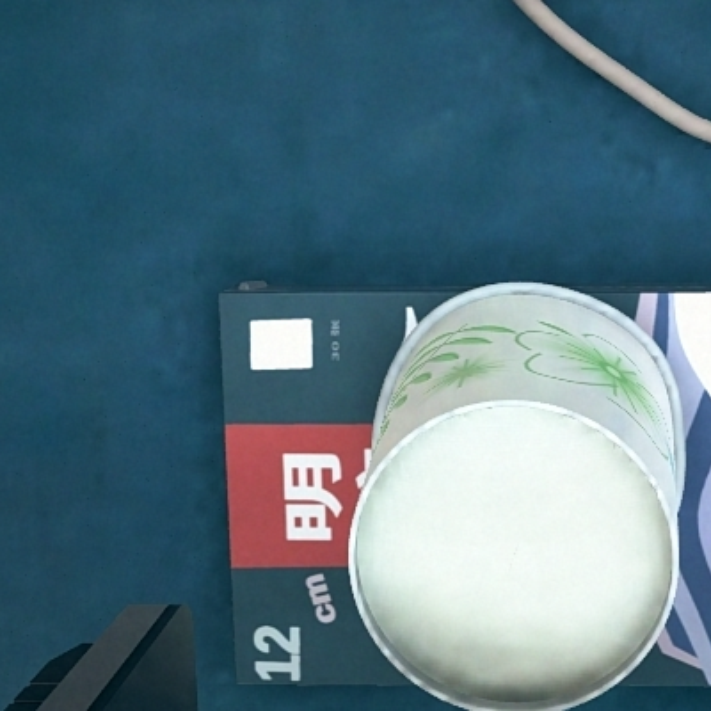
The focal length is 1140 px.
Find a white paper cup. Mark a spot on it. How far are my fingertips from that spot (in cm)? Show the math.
Where the fingertips would meet: at (529, 654), depth ≈ 15.0 cm
White paper cup: at (484, 468), depth ≈ 18.2 cm
Forward = object depth - fingertip depth = 18.2 - 15.0 = 3.2 cm
Right of the fingertips ≈ -0.7 cm
Down from the fingertips ≈ -2.1 cm
Straight-line distance = √(forward² + right² + down²) = √(3.2² + (-0.7)² + (-2.1)²) = 3.9 cm
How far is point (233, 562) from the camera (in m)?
0.269
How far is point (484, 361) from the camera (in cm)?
20.2
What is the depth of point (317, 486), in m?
0.266
